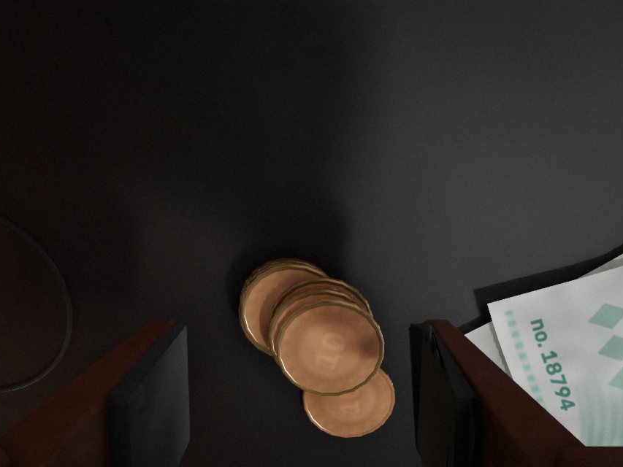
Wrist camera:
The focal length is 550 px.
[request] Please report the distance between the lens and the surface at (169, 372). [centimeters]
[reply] 10.0 centimeters
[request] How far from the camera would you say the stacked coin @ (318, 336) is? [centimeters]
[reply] 13.3 centimeters
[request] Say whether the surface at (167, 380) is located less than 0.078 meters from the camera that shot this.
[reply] no
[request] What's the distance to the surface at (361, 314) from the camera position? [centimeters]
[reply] 13.1 centimeters
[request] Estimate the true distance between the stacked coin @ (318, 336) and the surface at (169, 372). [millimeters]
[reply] 43 millimeters
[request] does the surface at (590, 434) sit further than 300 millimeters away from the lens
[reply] no
